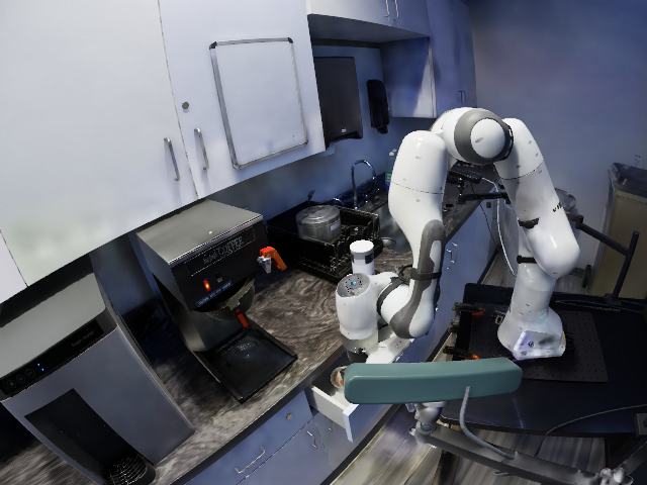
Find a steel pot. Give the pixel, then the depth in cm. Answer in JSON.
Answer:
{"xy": [315, 222], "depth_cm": 109.5}

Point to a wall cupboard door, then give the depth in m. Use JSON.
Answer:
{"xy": [273, 105], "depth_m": 0.832}

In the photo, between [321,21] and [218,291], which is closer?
[218,291]

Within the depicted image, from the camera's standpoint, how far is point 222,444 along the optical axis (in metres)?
0.607

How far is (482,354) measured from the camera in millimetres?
787

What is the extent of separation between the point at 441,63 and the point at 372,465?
2232 millimetres

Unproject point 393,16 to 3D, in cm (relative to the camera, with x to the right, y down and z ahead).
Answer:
(31.7, -101.9, 112.2)

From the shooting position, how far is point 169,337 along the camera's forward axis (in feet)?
3.163

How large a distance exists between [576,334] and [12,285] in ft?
5.000

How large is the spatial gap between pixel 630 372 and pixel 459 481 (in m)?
0.923

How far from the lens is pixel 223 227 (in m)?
0.589

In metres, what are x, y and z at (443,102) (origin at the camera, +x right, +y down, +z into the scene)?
(0.732, -0.855, 1.672)

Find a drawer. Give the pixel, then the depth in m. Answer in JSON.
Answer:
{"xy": [213, 474], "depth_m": 0.600}

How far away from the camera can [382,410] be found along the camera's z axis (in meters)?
1.309

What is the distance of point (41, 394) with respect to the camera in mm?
343

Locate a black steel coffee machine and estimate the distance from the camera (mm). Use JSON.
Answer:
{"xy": [195, 259], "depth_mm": 531}

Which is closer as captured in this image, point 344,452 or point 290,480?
point 290,480

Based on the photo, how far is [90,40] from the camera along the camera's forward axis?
0.430 meters

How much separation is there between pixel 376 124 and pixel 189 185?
126.0 centimetres

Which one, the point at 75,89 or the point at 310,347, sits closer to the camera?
the point at 75,89

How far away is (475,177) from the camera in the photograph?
106.7 cm
